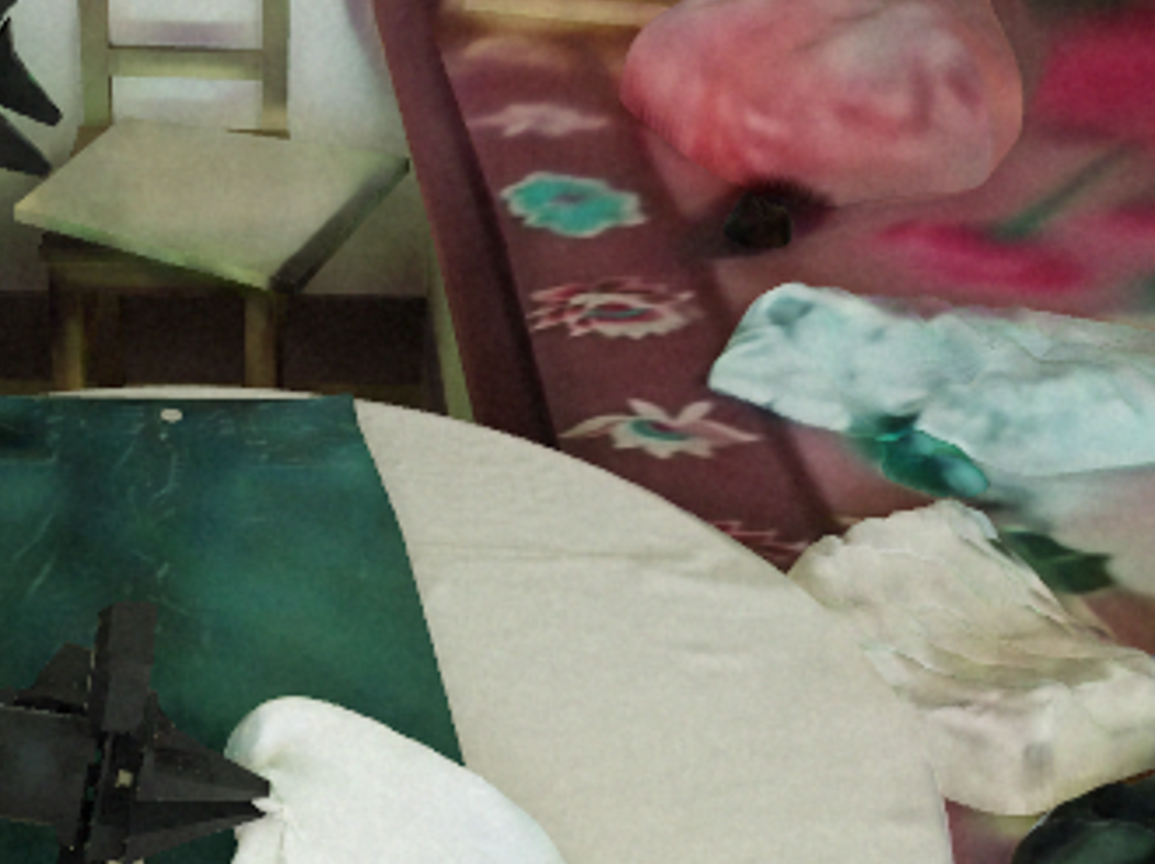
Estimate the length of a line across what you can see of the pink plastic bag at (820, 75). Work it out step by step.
Physical size: about 46.7 cm
Opposite edges: (623, 75), (1022, 75)
Size in pixels = 1022 - 623 = 399 px
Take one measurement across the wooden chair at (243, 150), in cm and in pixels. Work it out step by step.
Physical size: about 47.2 cm
Opposite edges: (73, 145), (394, 156)
Size in pixels = sqrt((394 - 73)^2 + (156 - 145)^2) = 321 px
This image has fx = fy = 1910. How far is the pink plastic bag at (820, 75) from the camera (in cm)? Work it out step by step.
Distance = focal length * physical size / size in pixels = 1910 * 46.7 / 399 = 223.6 cm
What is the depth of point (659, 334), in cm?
186.0
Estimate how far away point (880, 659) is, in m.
1.380
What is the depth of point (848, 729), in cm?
128.4
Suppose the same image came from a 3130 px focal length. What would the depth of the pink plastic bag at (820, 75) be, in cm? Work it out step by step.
Distance = focal length * physical size / size in pixels = 3130 * 46.7 / 399 = 366.3 cm
